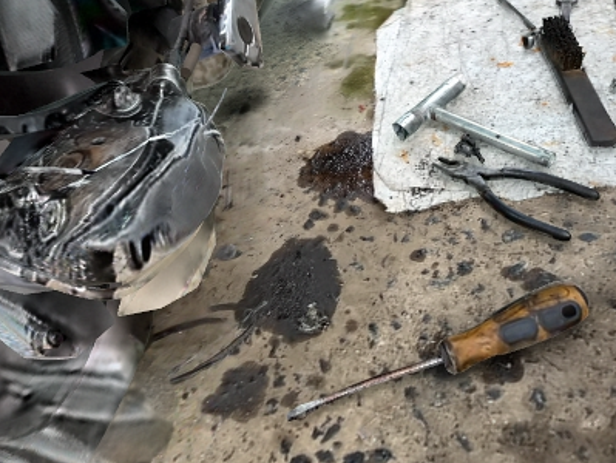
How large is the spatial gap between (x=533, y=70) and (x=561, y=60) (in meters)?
0.045

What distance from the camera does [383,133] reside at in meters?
0.618

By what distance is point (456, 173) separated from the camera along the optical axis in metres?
0.524

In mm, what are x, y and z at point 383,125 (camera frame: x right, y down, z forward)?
(91, -126, 628)

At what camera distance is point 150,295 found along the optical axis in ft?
0.808

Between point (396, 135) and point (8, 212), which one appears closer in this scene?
point (8, 212)

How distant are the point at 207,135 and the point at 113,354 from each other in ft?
0.949

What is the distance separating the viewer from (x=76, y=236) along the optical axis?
200 millimetres

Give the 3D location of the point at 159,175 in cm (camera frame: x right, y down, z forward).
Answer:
(-5.4, -2.2, 20.9)

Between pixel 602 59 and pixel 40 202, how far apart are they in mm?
628

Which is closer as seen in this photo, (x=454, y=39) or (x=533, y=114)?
(x=533, y=114)

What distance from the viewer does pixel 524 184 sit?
50.2 cm

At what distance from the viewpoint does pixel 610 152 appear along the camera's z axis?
1.632ft

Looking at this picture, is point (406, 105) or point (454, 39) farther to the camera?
point (454, 39)

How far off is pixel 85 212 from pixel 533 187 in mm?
419

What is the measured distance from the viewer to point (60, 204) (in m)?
0.202

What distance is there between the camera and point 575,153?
51.0 cm
